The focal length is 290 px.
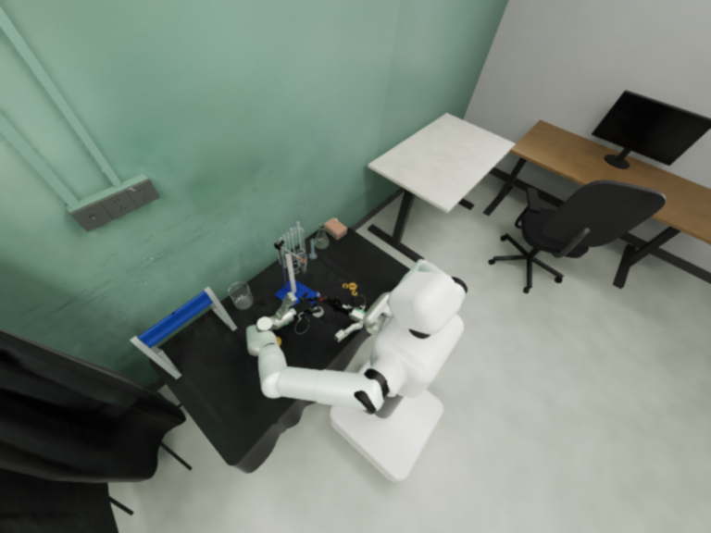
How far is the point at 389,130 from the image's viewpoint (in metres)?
2.221

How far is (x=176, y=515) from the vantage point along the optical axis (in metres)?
1.492

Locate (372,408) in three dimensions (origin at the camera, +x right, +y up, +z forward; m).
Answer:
(0.044, -0.363, 0.746)

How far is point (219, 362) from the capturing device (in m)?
1.233

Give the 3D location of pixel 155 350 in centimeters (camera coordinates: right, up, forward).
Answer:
(-80.9, -34.0, 118.2)

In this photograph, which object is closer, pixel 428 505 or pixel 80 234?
pixel 80 234

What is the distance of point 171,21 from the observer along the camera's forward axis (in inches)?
34.48

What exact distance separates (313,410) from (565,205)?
2.047 m

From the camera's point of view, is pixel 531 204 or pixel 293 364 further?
pixel 531 204

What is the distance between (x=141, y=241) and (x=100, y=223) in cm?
20.2

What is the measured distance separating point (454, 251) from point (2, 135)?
269.6 cm

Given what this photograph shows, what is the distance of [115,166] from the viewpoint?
38.40 inches

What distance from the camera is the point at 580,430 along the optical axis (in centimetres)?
189.2

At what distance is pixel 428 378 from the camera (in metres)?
0.787

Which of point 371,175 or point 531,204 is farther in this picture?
point 371,175

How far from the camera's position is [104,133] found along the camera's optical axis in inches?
35.58

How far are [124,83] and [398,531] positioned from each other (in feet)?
7.350
